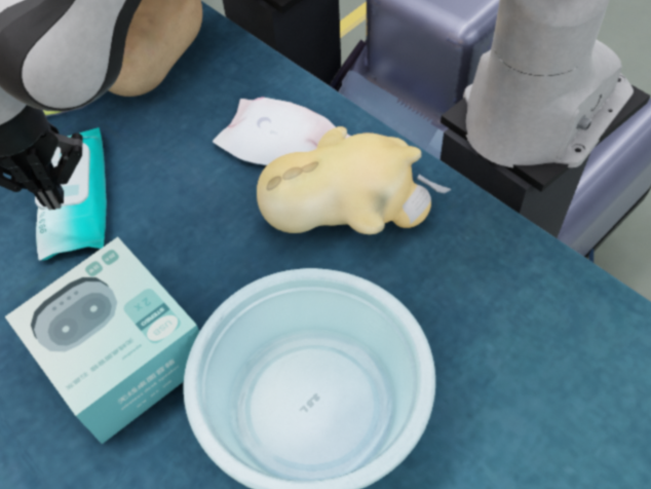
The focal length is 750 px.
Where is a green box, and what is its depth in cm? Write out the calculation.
Position in the image: (120, 322)
Opposite edges: (64, 275), (158, 400)
Size in the image = √((158 − 64)² + (400 − 275)²) = 156 px
Actual size ≈ 18.4 cm
Distance = focal length × actual size / size in the image = 750 × 18.4 / 156 = 88.5 cm
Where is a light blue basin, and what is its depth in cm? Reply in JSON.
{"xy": [307, 375], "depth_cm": 86.7}
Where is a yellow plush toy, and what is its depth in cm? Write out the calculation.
Position in the image: (331, 192)
Opposite edges: (258, 178), (412, 181)
Size in the image = √((412 − 258)² + (181 − 178)²) = 154 px
Actual size ≈ 18.4 cm
Distance = focal length × actual size / size in the image = 750 × 18.4 / 154 = 89.6 cm
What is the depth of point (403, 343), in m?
0.79
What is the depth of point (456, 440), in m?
0.81
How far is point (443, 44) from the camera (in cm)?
108.5
